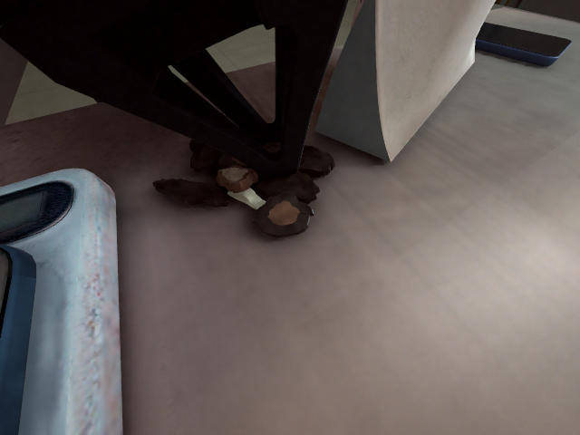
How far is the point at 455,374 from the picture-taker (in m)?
0.06

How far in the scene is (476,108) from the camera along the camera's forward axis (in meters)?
0.15

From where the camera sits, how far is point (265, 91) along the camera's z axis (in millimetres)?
165

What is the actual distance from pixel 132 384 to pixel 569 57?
17.33 inches

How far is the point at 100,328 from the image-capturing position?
0.201 ft

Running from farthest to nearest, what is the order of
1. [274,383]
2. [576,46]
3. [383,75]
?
[576,46]
[383,75]
[274,383]

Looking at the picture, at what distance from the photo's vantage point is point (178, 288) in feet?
0.26

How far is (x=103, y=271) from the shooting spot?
72 mm

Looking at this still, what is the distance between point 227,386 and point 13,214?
0.369 ft

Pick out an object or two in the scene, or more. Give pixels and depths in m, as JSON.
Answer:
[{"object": "phone", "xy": [533, 52], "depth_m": 0.184}, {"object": "brown kraft paper bag", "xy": [374, 62], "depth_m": 0.081}]

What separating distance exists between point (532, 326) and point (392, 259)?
2.04 inches

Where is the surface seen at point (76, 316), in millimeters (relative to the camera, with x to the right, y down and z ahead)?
(-67, 31, 58)

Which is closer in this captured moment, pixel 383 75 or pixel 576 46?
pixel 383 75

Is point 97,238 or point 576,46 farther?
point 576,46

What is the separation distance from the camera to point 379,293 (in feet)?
0.25

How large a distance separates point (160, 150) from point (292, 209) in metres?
0.10

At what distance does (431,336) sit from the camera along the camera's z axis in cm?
6.9

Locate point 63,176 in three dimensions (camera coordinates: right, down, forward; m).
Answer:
(-0.109, -0.020, 0.090)
